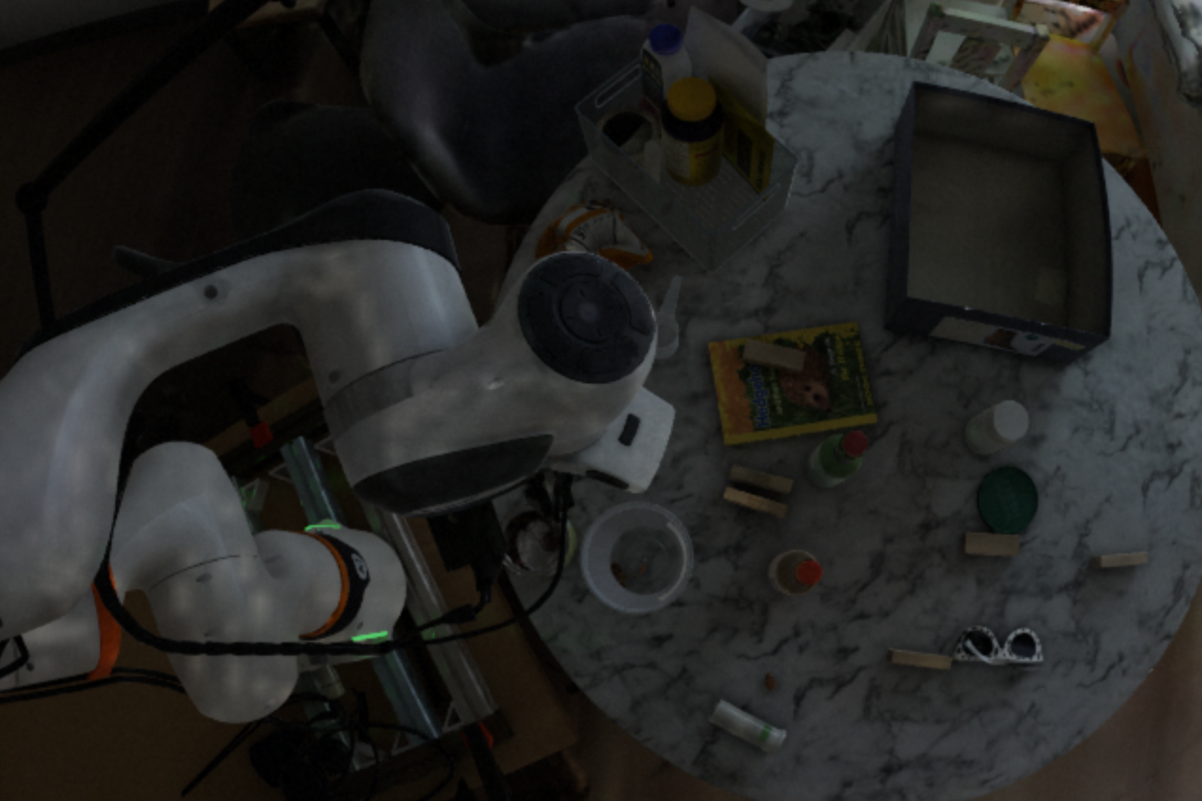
(1) I'm curious how wide the translucent plastic tub seen at (632, 539) is. Give it in cm. Round it. Number only.
Solution: 12
(2) What's the z-distance of the picture book seen at (760, 409) from the camera (cm)? Round it. Number only.
Solution: 91
